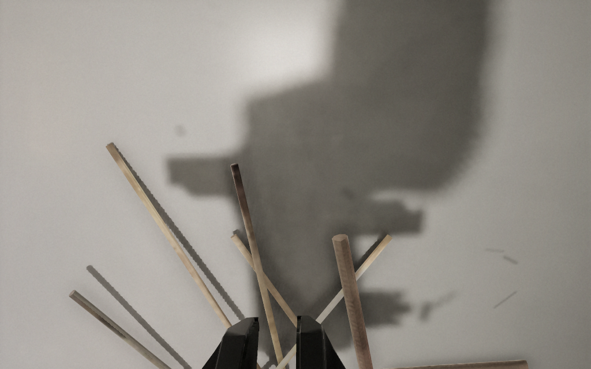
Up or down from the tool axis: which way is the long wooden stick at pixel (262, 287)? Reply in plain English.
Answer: In the gripper's own frame, pointing straight at the long wooden stick at pixel (262, 287) requires the gripper to move down.
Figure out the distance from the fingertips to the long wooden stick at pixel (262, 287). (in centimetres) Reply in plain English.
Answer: The long wooden stick at pixel (262, 287) is located 4.8cm from the end effector's fingertips.
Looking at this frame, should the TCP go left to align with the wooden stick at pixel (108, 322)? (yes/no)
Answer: yes
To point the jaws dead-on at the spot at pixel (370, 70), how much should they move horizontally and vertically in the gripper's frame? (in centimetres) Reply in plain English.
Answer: The alignment correction needed for the spot at pixel (370, 70) in the gripper's frame is 3.8cm right and 8.7cm up.
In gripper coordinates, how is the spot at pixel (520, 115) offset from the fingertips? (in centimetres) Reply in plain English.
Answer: The three-part move needed to put the fingertips on the spot at pixel (520, 115) is 10.5cm right, 6.8cm up and 5.0cm forward.
